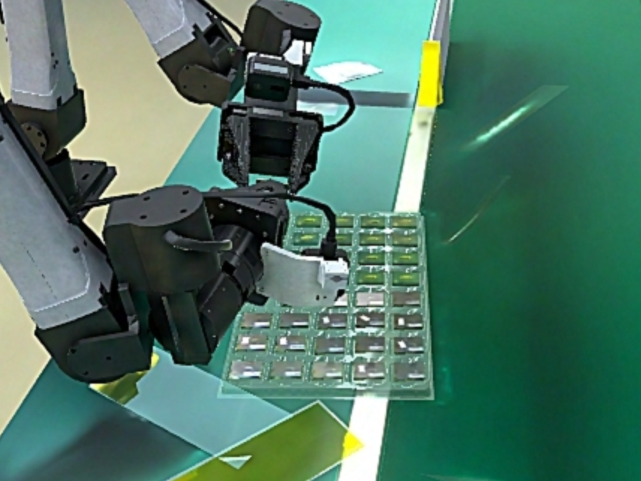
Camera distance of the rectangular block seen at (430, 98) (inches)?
53.6 inches, roughly.
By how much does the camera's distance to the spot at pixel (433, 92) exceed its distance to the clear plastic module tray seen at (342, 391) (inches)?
20.7 inches.
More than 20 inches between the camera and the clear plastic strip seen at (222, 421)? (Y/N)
Y
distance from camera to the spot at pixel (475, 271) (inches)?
39.4 inches.
